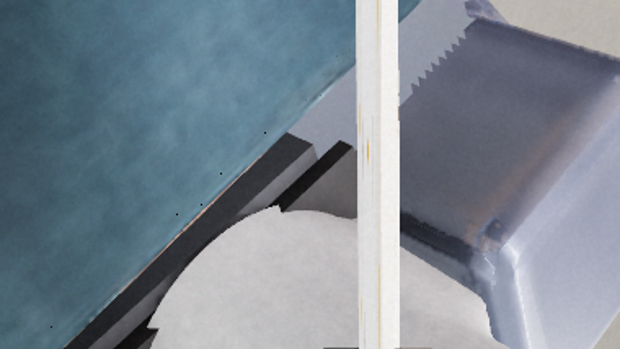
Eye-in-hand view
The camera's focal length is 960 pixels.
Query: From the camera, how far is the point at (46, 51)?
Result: 31.8 centimeters
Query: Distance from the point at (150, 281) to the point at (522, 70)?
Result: 34.9 centimeters
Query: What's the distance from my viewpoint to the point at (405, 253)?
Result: 44.4 centimeters
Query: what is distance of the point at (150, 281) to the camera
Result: 40.0 centimeters
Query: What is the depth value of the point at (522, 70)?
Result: 65.2 centimeters
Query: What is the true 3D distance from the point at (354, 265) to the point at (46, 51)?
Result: 15.9 centimeters
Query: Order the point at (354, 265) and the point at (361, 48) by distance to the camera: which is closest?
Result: the point at (361, 48)
